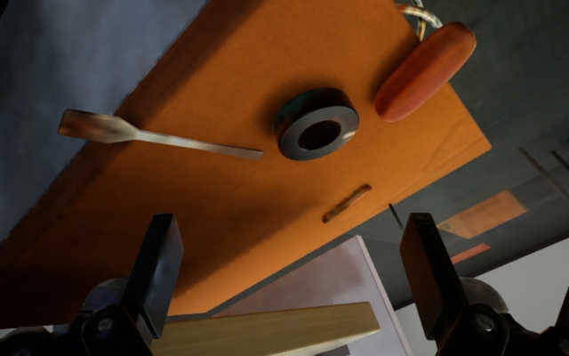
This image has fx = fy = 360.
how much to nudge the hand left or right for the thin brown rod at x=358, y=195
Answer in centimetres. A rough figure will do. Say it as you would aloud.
nine centimetres to the right

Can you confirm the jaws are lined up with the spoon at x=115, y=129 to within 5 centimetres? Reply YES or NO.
NO

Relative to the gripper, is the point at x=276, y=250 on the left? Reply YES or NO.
YES

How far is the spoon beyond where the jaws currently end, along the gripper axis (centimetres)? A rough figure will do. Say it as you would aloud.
nine centimetres

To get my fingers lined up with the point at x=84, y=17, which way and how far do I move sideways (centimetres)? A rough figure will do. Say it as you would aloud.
twenty centimetres to the left

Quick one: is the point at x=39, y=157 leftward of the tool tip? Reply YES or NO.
YES

